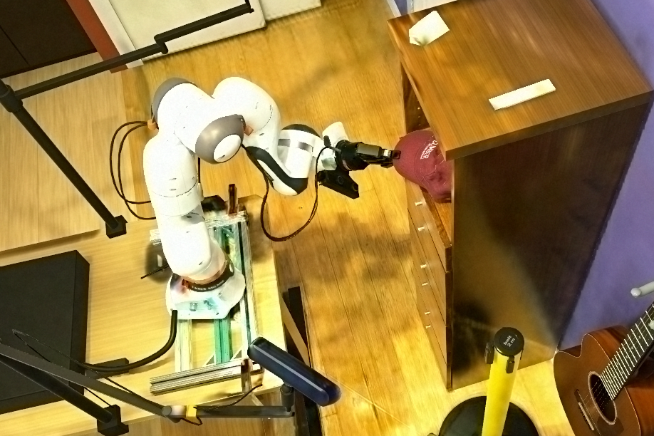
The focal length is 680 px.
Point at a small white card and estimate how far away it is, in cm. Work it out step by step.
Pixel: (432, 28)
Endpoints: (410, 41), (442, 19)
Apparent size = √((442 − 410)² + (41 − 19)²) = 39 px
Actual size ≈ 7.7 cm
Depth = focal length × actual size / apparent size = 680 × 7.7 / 39 = 134.3 cm
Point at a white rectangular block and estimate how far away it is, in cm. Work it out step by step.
Pixel: (513, 95)
Endpoints: (491, 105), (552, 84)
Apparent size = √((552 − 491)² + (105 − 84)²) = 65 px
Actual size ≈ 12.3 cm
Depth = focal length × actual size / apparent size = 680 × 12.3 / 65 = 128.7 cm
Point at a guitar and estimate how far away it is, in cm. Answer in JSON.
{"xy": [633, 402], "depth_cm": 141.9}
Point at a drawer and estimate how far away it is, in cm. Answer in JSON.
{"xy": [432, 220], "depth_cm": 161.1}
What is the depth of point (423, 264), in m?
1.995
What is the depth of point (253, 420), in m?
2.503
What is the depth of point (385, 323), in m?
2.646
